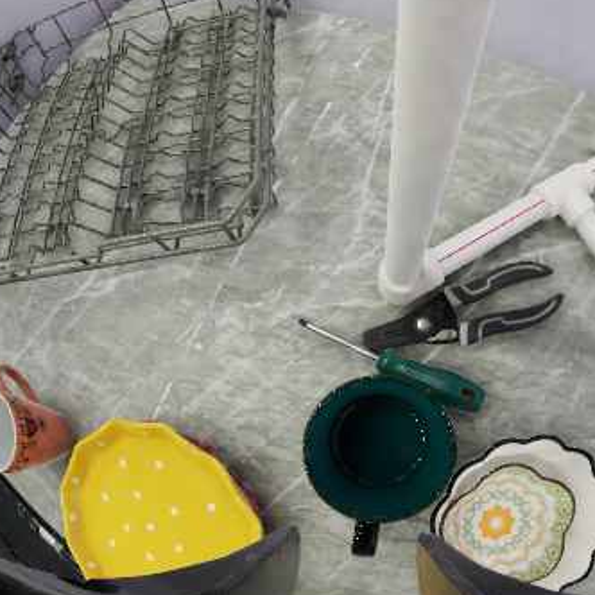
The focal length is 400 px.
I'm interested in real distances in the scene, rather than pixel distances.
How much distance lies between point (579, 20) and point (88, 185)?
595 mm

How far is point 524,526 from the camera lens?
0.24m

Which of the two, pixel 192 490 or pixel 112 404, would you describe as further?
pixel 112 404

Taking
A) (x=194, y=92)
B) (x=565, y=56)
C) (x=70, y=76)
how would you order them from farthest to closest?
(x=70, y=76), (x=194, y=92), (x=565, y=56)

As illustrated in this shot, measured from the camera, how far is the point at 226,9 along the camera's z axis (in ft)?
1.65

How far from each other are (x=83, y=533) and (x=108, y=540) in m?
0.03

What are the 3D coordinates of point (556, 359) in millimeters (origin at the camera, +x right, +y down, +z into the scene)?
(214, 59, 289)

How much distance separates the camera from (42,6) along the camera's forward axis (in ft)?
1.58

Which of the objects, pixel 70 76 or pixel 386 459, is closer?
pixel 386 459

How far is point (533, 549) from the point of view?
0.753 feet

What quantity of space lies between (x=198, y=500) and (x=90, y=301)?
0.22 m

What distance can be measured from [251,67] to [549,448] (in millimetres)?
511

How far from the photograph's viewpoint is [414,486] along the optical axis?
0.820 ft

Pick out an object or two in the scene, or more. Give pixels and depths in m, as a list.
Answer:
- wire dish rack (271, 9): 0.354 m
- orange-brown mug (18, 429): 0.268 m
- black pliers (434, 321): 0.311 m
- dark green mug (409, 434): 0.292 m
- green screwdriver (454, 391): 0.274 m

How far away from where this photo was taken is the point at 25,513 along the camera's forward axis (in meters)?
0.33

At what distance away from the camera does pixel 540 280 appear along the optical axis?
0.31 m

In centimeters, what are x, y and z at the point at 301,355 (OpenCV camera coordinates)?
(0.3, 4.8, 33.2)

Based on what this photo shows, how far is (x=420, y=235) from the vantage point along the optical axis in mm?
197
